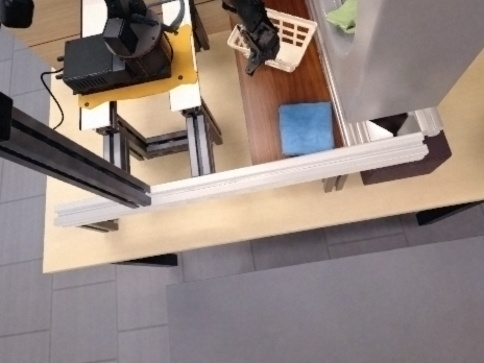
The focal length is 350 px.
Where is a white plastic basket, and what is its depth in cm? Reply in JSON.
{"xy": [294, 53], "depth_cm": 71.6}
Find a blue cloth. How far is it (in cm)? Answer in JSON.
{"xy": [305, 120], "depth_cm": 67.5}
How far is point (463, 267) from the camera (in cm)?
67.6
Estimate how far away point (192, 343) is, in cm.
71.7
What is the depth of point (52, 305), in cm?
155.1
